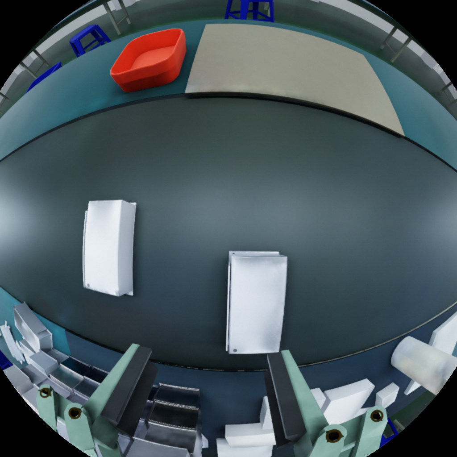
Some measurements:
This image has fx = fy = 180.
Could you work out how far sideways the hand has to go to line up with the off-white bottle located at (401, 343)?
28.9cm to the right to line up with the off-white bottle.
Quick one: lateral offset from the jaws to the red tray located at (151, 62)?
Looks like 12.0cm to the left.
What's the range from the camera to the red tray?
Maybe 20.1cm.
Closer to the jaws, point (210, 281) or is it the beige sheet located at (287, 73)?
closer: point (210, 281)
sideways offset point (393, 288) vs gripper
About 25.6cm to the right, I think.
State the up/down offset of the off-white bottle from the gripper's pointing line in the gripper's frame.
Around 11.7cm down, I think.
I need to line up with point (308, 98). How far sideways?
Looks like 12.3cm to the right.
How far forward along the gripper's pointing direction does the off-white bottle sit relative to the gripper's fingertips?
It's 5.1cm.
